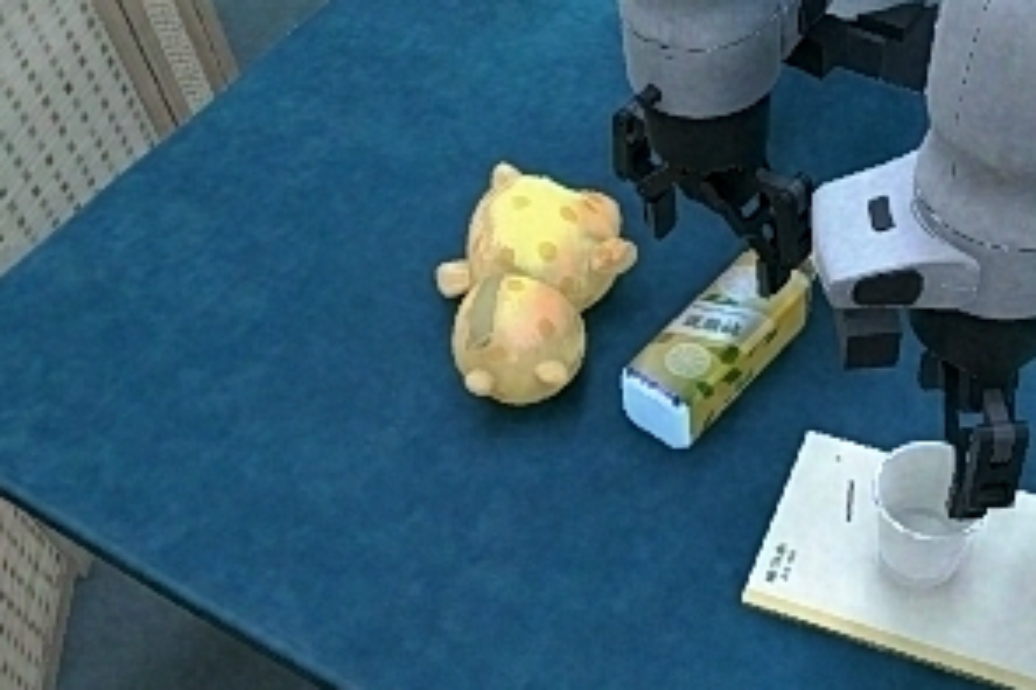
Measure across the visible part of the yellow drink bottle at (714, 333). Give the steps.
Actual size ≈ 6.8 cm
Edge pixels: (689, 308), (755, 374)
Size in pixels = sqrt((755 - 689)^2 + (374 - 308)^2) = 93 px
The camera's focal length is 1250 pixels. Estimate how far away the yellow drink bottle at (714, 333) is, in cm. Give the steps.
Depth = focal length * actual size / size in pixels = 1250 * 6.8 / 93 = 91.4 cm
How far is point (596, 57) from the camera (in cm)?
115.9
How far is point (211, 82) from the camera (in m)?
2.208
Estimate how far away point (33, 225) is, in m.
1.512
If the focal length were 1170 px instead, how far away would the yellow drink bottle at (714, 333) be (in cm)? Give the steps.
Depth = focal length * actual size / size in pixels = 1170 * 6.8 / 93 = 85.5 cm
